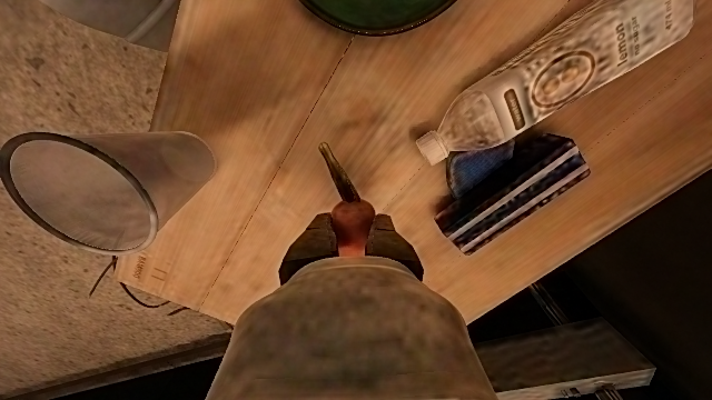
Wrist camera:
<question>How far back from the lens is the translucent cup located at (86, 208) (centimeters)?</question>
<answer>Around 19.7 centimeters.</answer>
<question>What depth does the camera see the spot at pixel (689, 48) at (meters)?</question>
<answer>Around 0.217 meters.</answer>
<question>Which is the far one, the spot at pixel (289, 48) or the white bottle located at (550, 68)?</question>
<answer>The spot at pixel (289, 48).</answer>
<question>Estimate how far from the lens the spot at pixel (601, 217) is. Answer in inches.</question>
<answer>Around 12.2 inches.</answer>
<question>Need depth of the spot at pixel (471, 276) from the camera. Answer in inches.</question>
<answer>Around 14.4 inches.</answer>
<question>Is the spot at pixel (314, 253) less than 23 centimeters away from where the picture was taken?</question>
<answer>Yes.</answer>
